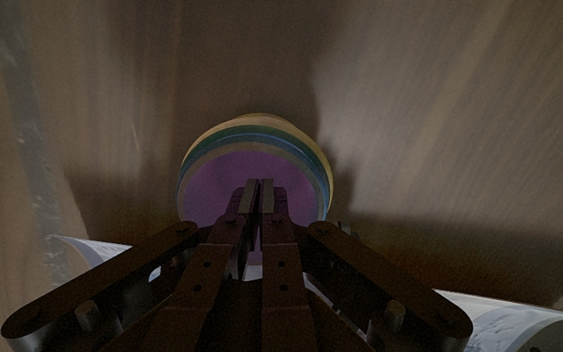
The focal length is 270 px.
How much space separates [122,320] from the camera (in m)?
0.090

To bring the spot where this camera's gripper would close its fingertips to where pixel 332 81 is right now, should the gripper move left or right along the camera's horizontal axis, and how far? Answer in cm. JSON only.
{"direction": "right", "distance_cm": 4.3}

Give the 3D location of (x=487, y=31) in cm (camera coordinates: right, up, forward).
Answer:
(11.8, 8.3, 15.7)

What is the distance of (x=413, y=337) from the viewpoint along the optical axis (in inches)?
2.99

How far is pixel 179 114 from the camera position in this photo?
0.578 feet

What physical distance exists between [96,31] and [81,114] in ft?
0.173

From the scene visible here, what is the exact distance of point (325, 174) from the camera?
14.3 centimetres

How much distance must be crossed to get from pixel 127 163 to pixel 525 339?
16.74 inches

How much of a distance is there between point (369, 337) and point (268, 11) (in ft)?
0.521

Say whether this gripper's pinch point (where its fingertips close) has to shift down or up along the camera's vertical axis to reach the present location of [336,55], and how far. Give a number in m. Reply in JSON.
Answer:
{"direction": "up", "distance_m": 0.084}

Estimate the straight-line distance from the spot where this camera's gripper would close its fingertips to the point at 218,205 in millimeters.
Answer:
40

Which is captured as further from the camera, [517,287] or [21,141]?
[517,287]

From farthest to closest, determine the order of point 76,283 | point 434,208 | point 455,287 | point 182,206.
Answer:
1. point 455,287
2. point 434,208
3. point 182,206
4. point 76,283

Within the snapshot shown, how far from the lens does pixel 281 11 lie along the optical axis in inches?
5.92

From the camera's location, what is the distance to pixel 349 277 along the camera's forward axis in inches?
3.66

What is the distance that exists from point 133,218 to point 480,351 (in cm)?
38.5

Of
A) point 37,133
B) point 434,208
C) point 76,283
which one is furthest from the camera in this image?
point 434,208

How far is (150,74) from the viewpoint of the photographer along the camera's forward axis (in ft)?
0.540

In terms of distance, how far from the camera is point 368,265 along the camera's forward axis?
0.091m

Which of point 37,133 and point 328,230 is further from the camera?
point 37,133

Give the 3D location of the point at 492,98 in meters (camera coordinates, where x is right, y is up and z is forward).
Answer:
(0.136, 0.050, 0.175)

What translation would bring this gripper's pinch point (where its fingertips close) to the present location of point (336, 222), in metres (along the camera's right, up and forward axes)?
(0.044, -0.014, 0.007)

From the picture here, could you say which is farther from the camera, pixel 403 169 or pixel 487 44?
pixel 403 169

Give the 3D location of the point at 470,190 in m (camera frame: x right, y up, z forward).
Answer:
(0.144, -0.011, 0.207)

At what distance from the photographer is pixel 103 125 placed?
179mm

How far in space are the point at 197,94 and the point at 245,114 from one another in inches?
1.25

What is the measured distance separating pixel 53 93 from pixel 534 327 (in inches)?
18.23
